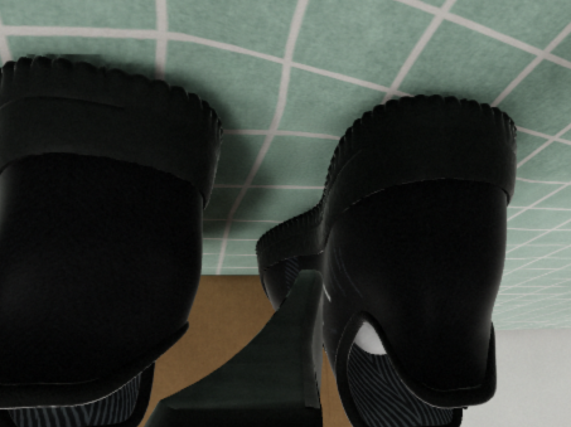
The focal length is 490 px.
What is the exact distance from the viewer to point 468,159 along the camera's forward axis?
0.579 feet

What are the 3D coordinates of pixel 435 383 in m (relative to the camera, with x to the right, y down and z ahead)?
(0.049, 0.056, 0.162)

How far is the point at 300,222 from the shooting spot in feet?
0.98

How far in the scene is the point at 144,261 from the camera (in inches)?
6.34

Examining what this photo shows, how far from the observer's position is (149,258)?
162 mm

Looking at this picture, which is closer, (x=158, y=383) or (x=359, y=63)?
(x=359, y=63)

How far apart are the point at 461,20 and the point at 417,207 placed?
6.6 centimetres

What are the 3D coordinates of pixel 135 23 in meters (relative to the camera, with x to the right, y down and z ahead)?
(-0.046, -0.058, 0.150)

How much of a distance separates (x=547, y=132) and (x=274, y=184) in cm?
13.8

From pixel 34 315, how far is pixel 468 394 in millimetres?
136

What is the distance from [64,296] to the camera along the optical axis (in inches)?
6.10

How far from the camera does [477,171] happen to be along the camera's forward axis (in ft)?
0.58

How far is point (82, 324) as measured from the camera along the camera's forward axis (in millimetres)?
158

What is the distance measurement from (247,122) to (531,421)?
0.96m

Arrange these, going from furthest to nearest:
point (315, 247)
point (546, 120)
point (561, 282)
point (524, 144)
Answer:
point (561, 282) → point (315, 247) → point (524, 144) → point (546, 120)

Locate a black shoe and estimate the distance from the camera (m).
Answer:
(398, 195), 0.184 m

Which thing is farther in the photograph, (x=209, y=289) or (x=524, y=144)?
(x=209, y=289)

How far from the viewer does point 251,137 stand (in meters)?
0.22
